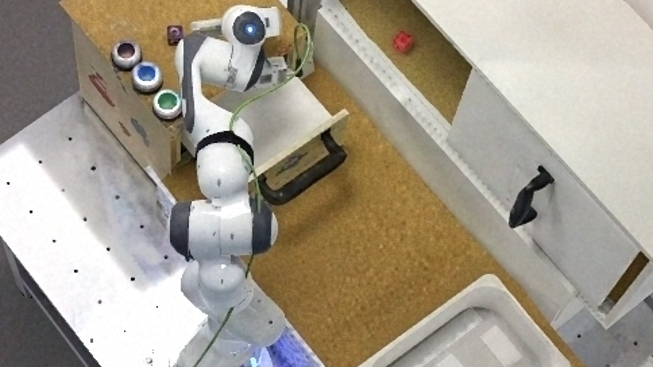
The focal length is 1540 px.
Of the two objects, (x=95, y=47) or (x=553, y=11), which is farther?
(x=95, y=47)

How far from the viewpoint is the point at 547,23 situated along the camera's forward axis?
316.4cm

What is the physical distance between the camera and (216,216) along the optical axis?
3.024m

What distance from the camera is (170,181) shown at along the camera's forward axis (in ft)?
11.985

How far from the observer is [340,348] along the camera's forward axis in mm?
3511

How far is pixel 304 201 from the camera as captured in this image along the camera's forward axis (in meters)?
3.654

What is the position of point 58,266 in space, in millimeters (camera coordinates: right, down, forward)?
(-650, 201, 3746)

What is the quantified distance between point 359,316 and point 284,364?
0.257 m

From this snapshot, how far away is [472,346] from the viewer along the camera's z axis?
353.2cm

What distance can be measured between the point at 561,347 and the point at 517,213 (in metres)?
0.466

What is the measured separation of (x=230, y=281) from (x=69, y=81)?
1.961 metres

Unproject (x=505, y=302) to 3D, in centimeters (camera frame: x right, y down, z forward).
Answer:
(40.7, 27.2, 351.4)

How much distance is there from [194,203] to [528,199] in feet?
2.235

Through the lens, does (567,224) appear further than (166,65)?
No

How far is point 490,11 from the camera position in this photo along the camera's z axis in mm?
3165

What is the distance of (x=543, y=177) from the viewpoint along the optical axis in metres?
3.141
